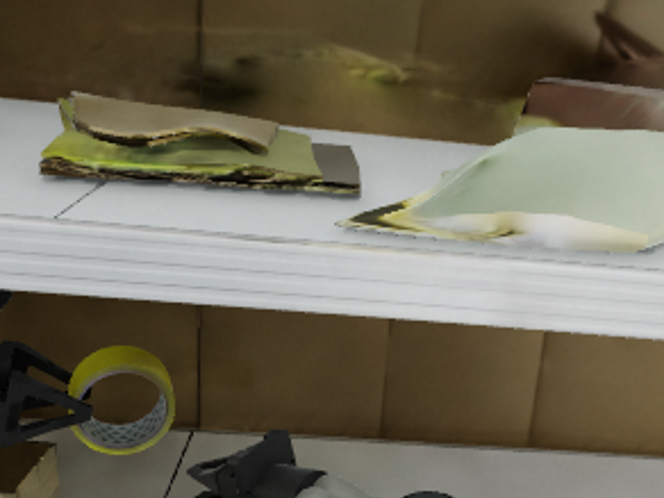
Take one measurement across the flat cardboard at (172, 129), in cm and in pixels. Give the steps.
Real size ~ 16.5 cm
Opposite edges: (72, 115), (272, 143)
Apparent size = sqrt((272 - 72)**2 + (143 - 115)**2) = 202 px
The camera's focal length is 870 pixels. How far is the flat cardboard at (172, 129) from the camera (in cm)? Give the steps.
Depth = focal length * real size / apparent size = 870 * 16.5 / 202 = 71.1 cm
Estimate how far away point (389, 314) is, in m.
0.62
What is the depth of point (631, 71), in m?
1.10
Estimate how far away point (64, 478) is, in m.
1.05
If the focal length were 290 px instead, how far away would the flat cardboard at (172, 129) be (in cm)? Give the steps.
Depth = focal length * real size / apparent size = 290 * 16.5 / 202 = 23.7 cm
